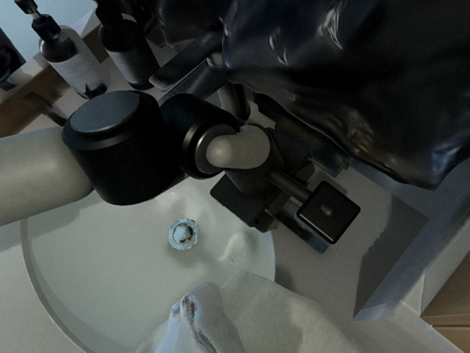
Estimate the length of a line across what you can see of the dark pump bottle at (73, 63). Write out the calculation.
Real size ≈ 5.9 cm
Opposite edges: (60, 74), (91, 51)
Size in the image = sqrt((91 - 60)^2 + (74 - 51)^2) = 39 px
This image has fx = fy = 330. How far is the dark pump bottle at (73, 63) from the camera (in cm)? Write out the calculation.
Distance from the camera = focal length * real size / size in the image = 330 * 5.9 / 39 = 49.9 cm
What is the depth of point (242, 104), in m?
0.47
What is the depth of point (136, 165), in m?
0.21
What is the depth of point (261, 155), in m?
0.28
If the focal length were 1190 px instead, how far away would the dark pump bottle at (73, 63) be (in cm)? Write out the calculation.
Distance from the camera = focal length * real size / size in the image = 1190 * 5.9 / 39 = 180.0 cm
